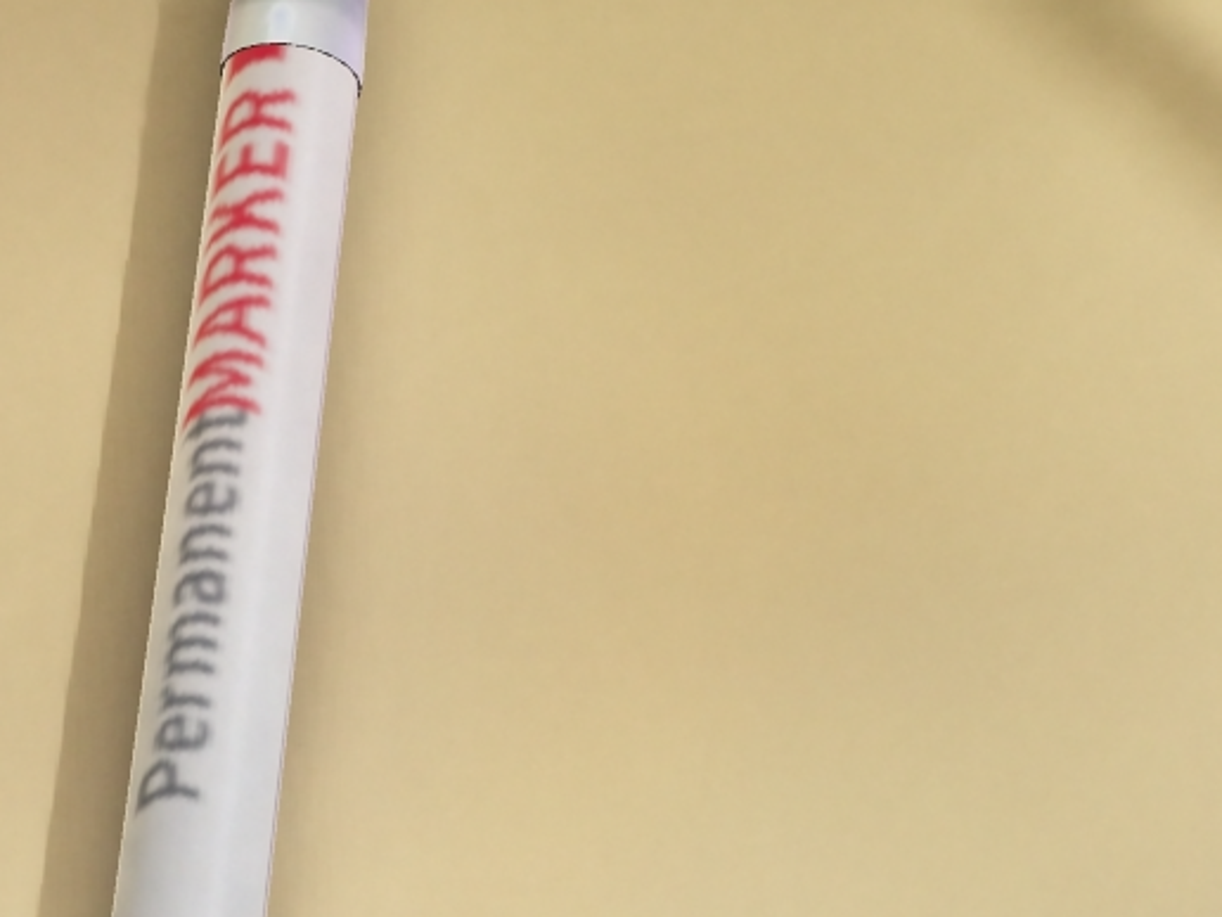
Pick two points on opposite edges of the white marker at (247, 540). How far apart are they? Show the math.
Real size ≈ 1.5 cm
Edges: (163, 530), (307, 548)
Size in the image = √((307 - 163)² + (548 - 530)²) = 145 px
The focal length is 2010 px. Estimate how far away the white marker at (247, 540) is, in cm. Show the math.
Depth = focal length · real size / size in the image = 2010 · 1.5 / 145 = 20.8 cm
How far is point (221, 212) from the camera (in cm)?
21.8
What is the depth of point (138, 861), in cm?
19.5
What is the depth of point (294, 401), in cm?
21.1
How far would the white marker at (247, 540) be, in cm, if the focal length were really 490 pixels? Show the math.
Depth = focal length · real size / size in the image = 490 · 1.5 / 145 = 5.1 cm
